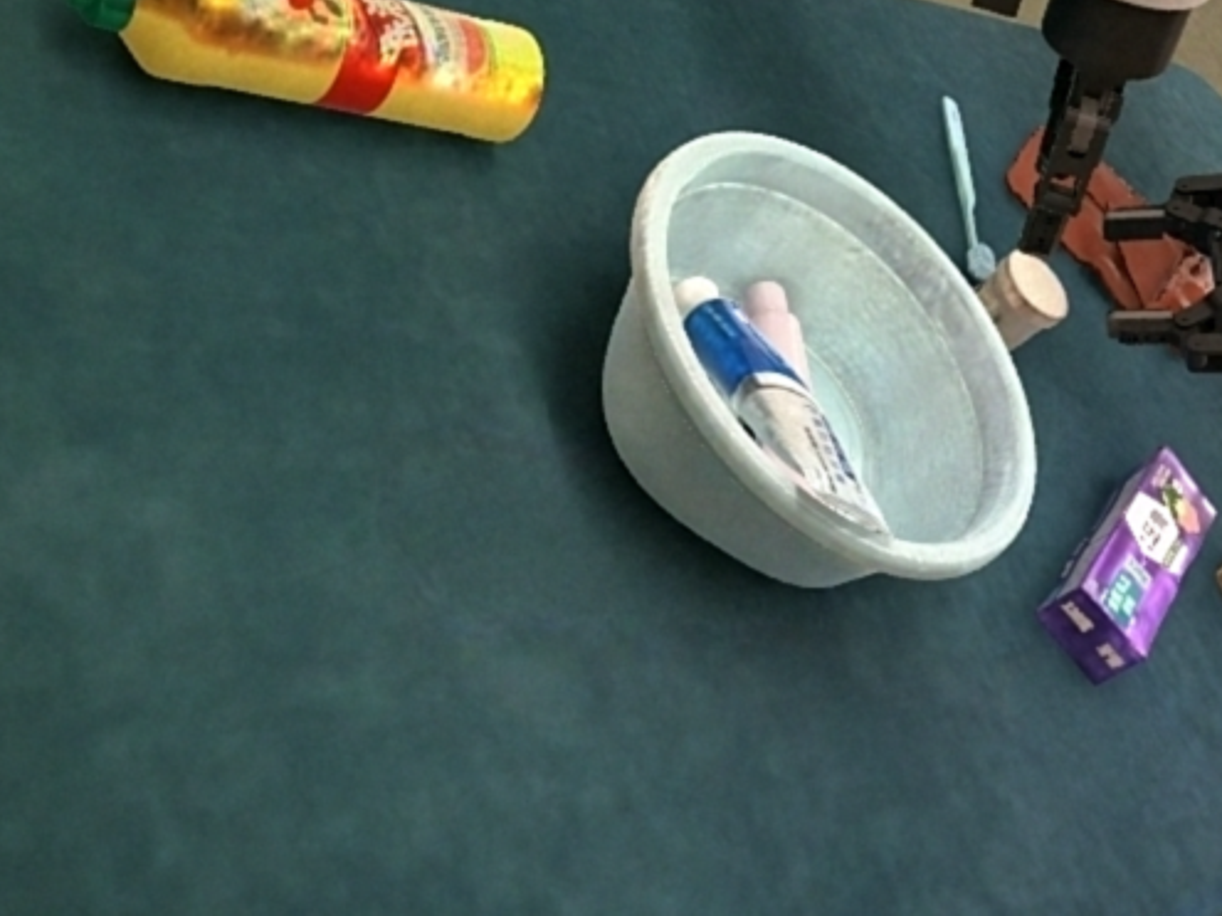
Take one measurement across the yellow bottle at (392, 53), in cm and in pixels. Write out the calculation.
Real size ≈ 20.2 cm
Edges: (135, 2), (543, 83)
Size in pixels = √((543 − 135)² + (83 − 2)²) = 416 px
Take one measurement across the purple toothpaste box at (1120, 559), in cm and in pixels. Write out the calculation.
Real size ≈ 6.5 cm
Edges: (1083, 537), (1176, 592)
Size in pixels = √((1176 − 1083)² + (592 − 537)²) = 108 px
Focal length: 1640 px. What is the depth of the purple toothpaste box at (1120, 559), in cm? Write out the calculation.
Depth = focal length × real size ÷ size in pixels = 1640 × 6.5 ÷ 108 = 98.7 cm
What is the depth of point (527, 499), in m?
0.755
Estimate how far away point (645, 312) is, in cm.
74.3
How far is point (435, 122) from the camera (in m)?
0.822
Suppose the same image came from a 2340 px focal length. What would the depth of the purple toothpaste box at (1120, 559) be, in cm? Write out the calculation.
Depth = focal length × real size ÷ size in pixels = 2340 × 6.5 ÷ 108 = 140.8 cm
